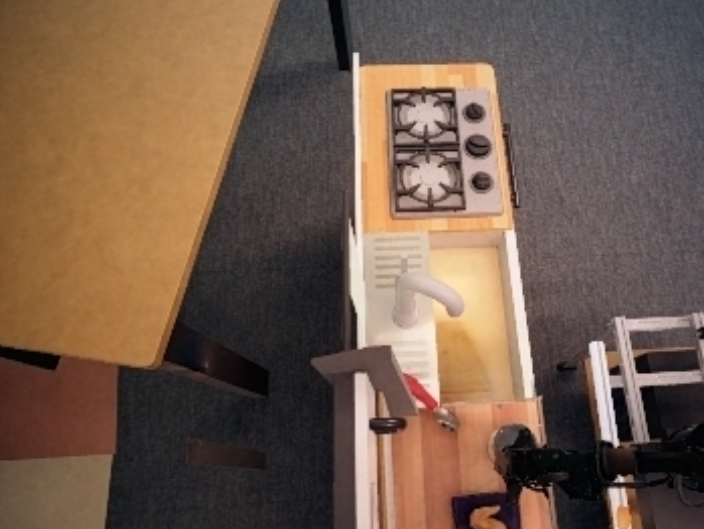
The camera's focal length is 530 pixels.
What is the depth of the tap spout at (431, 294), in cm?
77.0
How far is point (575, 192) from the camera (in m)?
1.633
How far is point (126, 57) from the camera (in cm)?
86.3
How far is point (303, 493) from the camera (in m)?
1.302
